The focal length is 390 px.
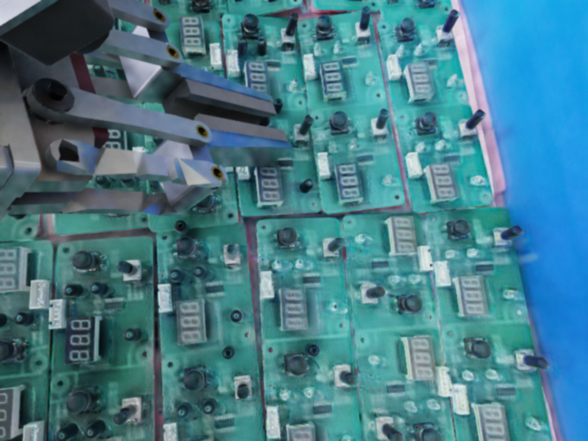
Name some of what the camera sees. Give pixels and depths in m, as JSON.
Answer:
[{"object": "circuit panel", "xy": [351, 178], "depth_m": 0.232}]

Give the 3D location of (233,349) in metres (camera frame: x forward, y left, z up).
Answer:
(0.206, 0.032, -0.068)

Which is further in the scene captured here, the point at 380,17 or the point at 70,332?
the point at 380,17

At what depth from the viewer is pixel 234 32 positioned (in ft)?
0.846

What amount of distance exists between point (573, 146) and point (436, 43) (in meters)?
0.121

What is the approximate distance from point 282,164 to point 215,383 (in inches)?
5.15

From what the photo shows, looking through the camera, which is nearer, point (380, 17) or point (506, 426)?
point (506, 426)

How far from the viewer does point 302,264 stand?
0.736ft

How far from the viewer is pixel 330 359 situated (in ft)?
0.717

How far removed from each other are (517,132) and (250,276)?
18.0 centimetres

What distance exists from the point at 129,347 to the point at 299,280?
0.099 metres

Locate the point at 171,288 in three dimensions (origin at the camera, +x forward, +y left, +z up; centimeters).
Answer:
(21.8, 6.8, -3.8)

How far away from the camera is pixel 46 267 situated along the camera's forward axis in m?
0.212

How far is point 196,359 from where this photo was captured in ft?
0.690

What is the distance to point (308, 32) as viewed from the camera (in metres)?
0.268

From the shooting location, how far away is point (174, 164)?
0.136 meters

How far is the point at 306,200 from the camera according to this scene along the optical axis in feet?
0.791

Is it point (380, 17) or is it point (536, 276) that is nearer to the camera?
point (536, 276)
